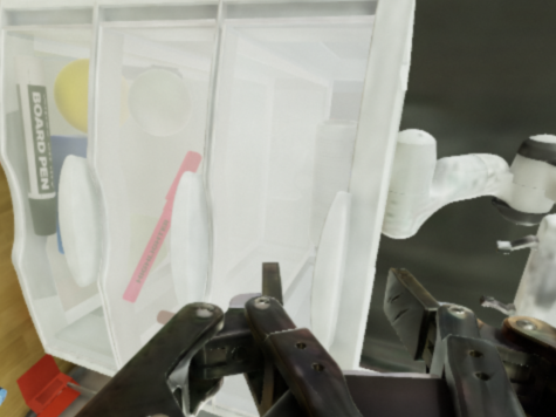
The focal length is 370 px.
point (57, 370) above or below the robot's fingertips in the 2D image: Below
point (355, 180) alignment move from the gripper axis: Right 1.3 centimetres, up 4.3 centimetres
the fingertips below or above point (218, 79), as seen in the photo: Below
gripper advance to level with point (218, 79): 5.0 centimetres
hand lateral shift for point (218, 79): Left 5.4 centimetres
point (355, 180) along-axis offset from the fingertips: 1.9 centimetres
